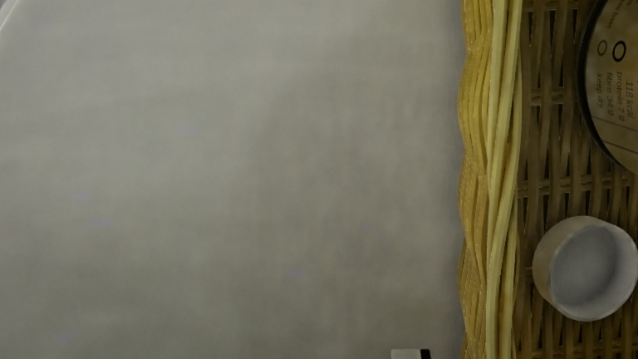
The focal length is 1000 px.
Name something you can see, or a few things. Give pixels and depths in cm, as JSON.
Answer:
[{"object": "white cap", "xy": [601, 263], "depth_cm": 30.5}]

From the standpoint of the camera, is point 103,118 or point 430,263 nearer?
point 103,118

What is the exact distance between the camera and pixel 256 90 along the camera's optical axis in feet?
0.891

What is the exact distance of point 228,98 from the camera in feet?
0.886

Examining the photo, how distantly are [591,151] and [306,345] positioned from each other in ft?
0.334

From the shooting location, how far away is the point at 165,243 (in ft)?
0.902

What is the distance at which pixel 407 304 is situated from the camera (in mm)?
299

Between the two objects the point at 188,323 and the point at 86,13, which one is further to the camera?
the point at 188,323

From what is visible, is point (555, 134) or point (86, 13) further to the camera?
point (555, 134)

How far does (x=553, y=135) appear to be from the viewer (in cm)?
29.4

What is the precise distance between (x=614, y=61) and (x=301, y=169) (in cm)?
8.9

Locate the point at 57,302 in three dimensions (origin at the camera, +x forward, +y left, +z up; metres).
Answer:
(0.270, 0.071, -0.033)

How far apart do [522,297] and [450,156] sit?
0.161ft

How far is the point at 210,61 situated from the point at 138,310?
7.2 cm

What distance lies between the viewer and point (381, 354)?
301mm

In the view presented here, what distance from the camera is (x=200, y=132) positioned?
0.886 ft

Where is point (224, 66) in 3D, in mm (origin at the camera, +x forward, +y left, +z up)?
(268, 25, 30)

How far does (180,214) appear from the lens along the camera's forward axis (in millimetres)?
274
